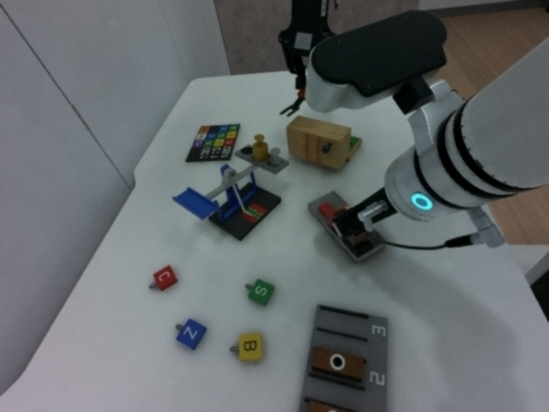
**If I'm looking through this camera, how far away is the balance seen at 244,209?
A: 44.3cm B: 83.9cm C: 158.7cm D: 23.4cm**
A

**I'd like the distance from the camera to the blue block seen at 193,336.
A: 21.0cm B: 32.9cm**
B

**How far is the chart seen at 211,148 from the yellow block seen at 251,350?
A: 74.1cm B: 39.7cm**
B

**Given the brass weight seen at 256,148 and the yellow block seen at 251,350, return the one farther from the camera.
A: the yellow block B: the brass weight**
B

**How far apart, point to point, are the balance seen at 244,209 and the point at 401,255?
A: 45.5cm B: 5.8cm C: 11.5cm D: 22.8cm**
D

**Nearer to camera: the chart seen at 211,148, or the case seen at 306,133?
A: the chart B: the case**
B

